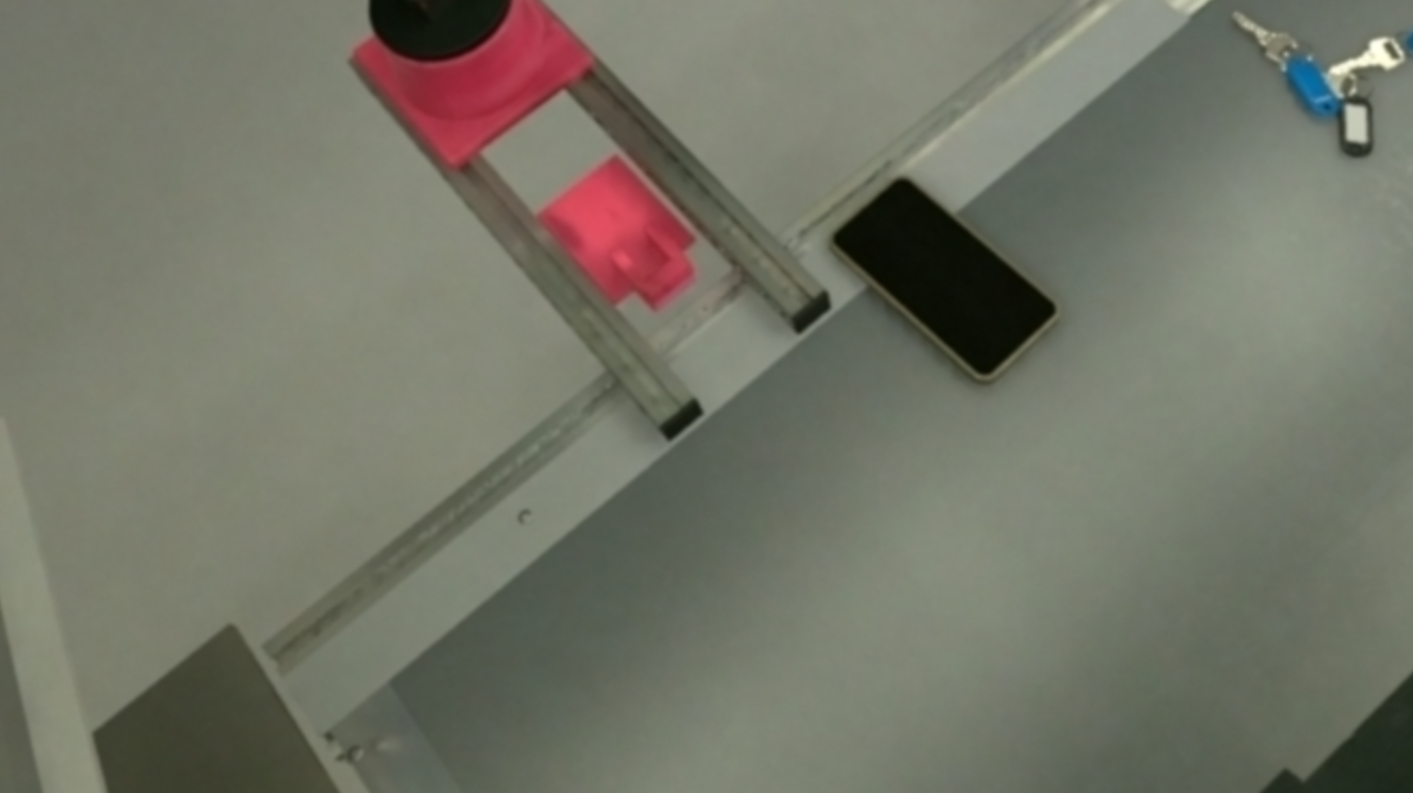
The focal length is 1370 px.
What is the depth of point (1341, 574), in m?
0.807
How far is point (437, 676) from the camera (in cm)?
83.7
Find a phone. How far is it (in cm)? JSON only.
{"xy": [885, 254], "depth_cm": 92.1}
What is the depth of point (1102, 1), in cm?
101.8
